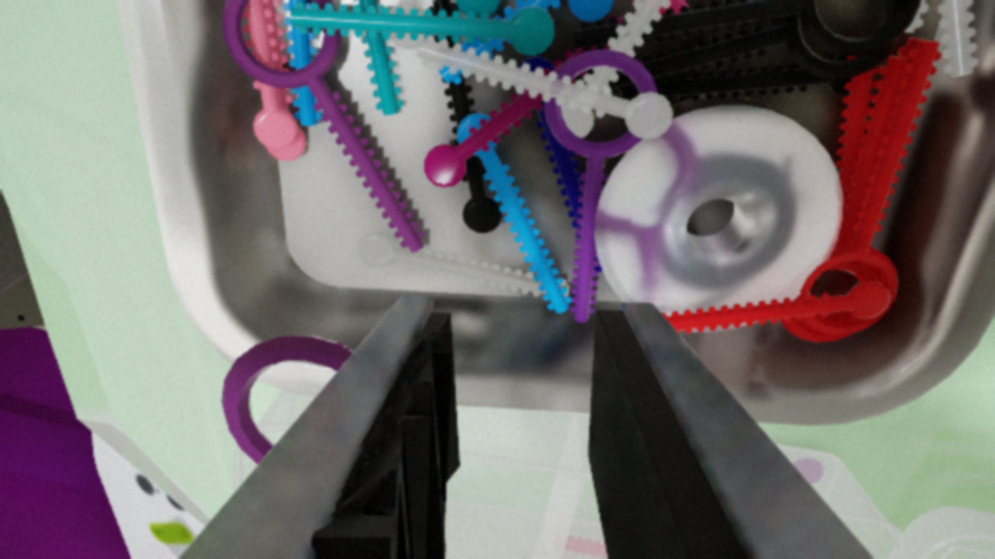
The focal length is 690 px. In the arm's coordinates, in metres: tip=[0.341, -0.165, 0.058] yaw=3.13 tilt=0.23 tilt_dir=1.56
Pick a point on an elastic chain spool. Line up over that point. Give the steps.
Elastic chain spool: pixel (700, 135)
Where the gripper would land: (525, 136)
Gap right in the image ≈ 0.043 m
Gap up in the image ≈ 0.005 m
Image right, in the arm's axes = (cos(yaw), sin(yaw)) = (cos(3.13), sin(3.13)) = (-1.000, 0.012)
Image up, in the arm's axes = (-sin(yaw), cos(yaw)) = (-0.012, -1.000)
Move = gap right × image right + gap up × image up = 0.043 × (-1.000, 0.012) + 0.005 × (-0.012, -1.000) = (-0.043, -0.004) m
New position = tip + move = (0.341, -0.165) + (-0.043, -0.004) = (0.298, -0.169) m
Distance to move = √((-0.043)² + (-0.004)²) = 0.043 m
Lined up before the move (within 0.02 m)? 0.043 ≥ 0.02, so no
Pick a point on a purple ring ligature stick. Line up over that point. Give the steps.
Purple ring ligature stick: pixel (552, 121)
Where the gripper would land: (525, 136)
Gap right in the image ≈ 0.007 m
Gap up in the image ≈ 0.008 m
Image right, in the arm's axes = (cos(yaw), sin(yaw)) = (cos(3.13), sin(3.13)) = (-1.000, 0.012)
Image up, in the arm's axes = (-sin(yaw), cos(yaw)) = (-0.012, -1.000)
Move = gap right × image right + gap up × image up = 0.007 × (-1.000, 0.012) + 0.008 × (-0.012, -1.000) = (-0.007, -0.008) m
New position = tip + move = (0.341, -0.165) + (-0.007, -0.008) = (0.334, -0.173) m
Distance to move = √((-0.007)² + (-0.008)²) = 0.011 m
Lined up before the move (within 0.02 m)? 0.011 < 0.02, so yes
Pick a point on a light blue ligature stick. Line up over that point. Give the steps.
Light blue ligature stick: pixel (516, 215)
Where the gripper would land: (525, 136)
Gap right in the image ≈ -0.001 m
Gap up in the image ≈ -0.019 m
Image right, in the arm's axes = (cos(yaw), sin(yaw)) = (cos(3.13), sin(3.13)) = (-1.000, 0.012)
Image up, in the arm's axes = (-sin(yaw), cos(yaw)) = (-0.012, -1.000)
Move = gap right × image right + gap up × image up = -0.001 × (-1.000, 0.012) + (-0.019) × (-0.012, -1.000) = (0.001, 0.019) m
New position = tip + move = (0.341, -0.165) + (0.001, 0.019) = (0.342, -0.146) m
Distance to move = √(0.001² + 0.019²) = 0.019 m
Lined up before the move (within 0.02 m)? 0.019 < 0.02, so yes
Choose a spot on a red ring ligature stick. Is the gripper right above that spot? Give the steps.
Red ring ligature stick: pixel (925, 62)
Where the gripper would land: (525, 136)
Gap right in the image ≈ 0.091 m
Gap up in the image ≈ 0.023 m
Image right, in the arm's axes = (cos(yaw), sin(yaw)) = (cos(3.13), sin(3.13)) = (-1.000, 0.012)
Image up, in the arm's axes = (-sin(yaw), cos(yaw)) = (-0.012, -1.000)
Move = gap right × image right + gap up × image up = 0.091 × (-1.000, 0.012) + 0.023 × (-0.012, -1.000) = (-0.091, -0.022) m
New position = tip + move = (0.341, -0.165) + (-0.091, -0.022) = (0.250, -0.187) m
Distance to move = √((-0.091)² + (-0.022)²) = 0.094 m
Lined up (within 0.02 m)? 0.094 ≥ 0.02, so no
